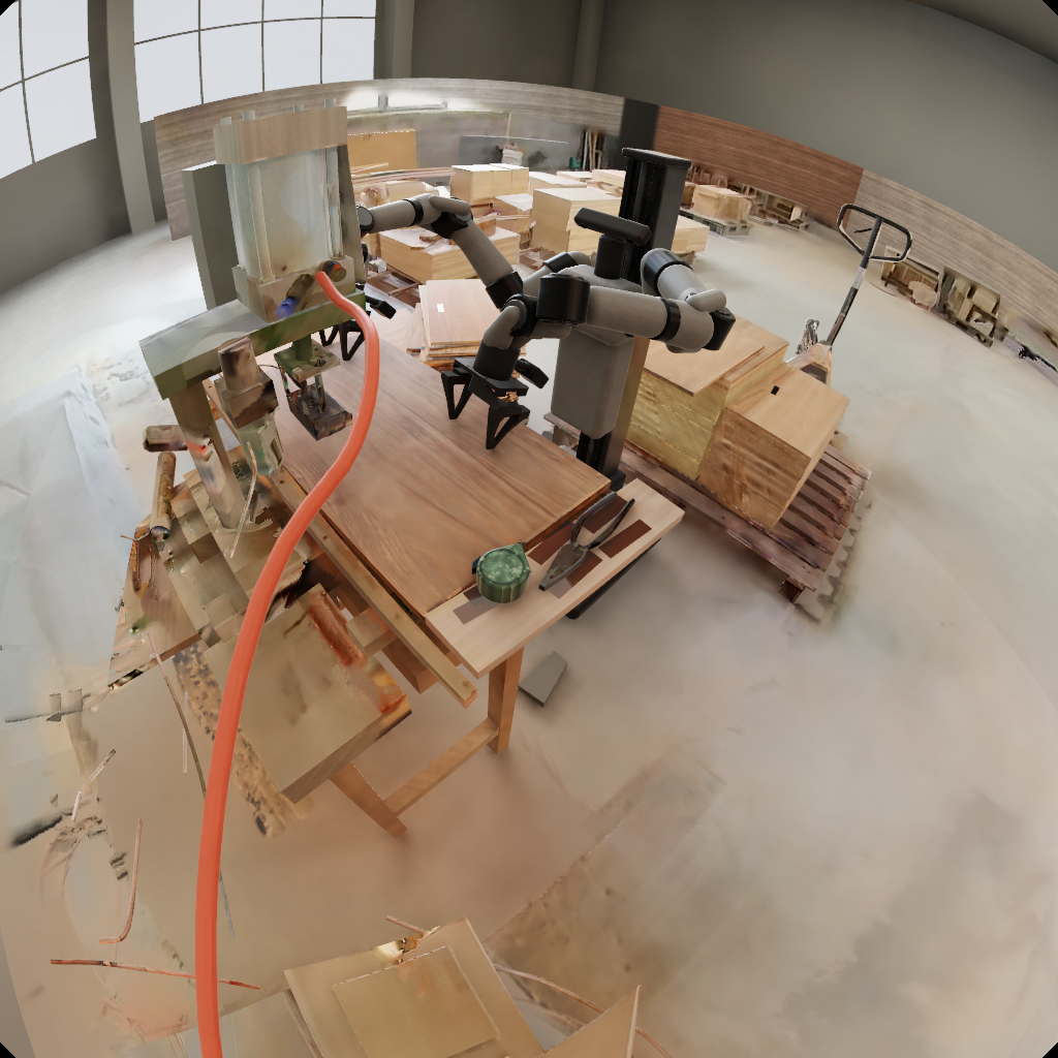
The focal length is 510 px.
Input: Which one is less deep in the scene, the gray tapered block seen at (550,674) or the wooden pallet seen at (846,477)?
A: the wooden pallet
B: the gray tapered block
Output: B
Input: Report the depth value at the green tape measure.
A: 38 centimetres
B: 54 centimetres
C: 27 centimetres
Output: B
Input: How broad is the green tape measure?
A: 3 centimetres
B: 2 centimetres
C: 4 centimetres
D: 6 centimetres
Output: D
